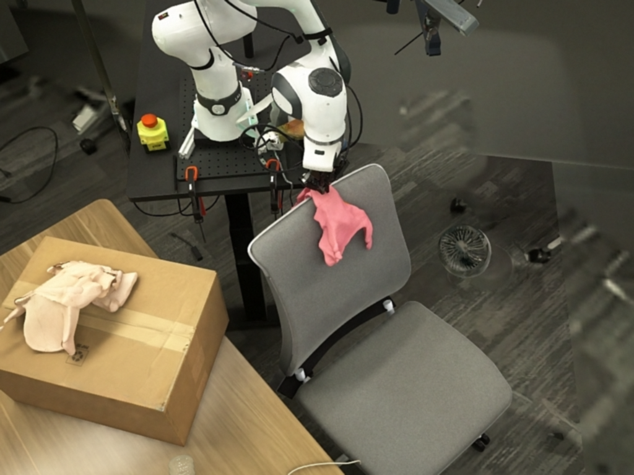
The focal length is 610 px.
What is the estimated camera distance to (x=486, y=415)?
5.535ft

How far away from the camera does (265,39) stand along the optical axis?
2.052 metres

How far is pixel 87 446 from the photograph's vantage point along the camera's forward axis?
148.6 cm

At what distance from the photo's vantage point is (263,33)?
6.803 ft

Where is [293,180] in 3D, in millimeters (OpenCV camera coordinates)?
(-65, -157, 1689)

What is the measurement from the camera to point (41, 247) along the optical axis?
1.509 meters

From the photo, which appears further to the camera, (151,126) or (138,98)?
(138,98)

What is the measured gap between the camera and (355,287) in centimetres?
164.4

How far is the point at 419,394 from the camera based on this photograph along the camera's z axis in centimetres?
171.4

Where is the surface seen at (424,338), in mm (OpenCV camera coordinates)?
(321, 301, 1815)

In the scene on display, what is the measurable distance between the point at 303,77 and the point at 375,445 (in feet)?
3.219

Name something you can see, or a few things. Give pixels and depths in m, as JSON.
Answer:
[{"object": "emergency stop button", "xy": [152, 138], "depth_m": 1.704}]

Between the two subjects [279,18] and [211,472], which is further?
[279,18]

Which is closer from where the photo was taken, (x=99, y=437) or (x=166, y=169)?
(x=99, y=437)

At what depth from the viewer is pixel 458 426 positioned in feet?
5.457

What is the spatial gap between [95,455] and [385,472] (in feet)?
2.382

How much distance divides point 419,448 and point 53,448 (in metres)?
0.928

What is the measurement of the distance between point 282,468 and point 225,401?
0.731ft
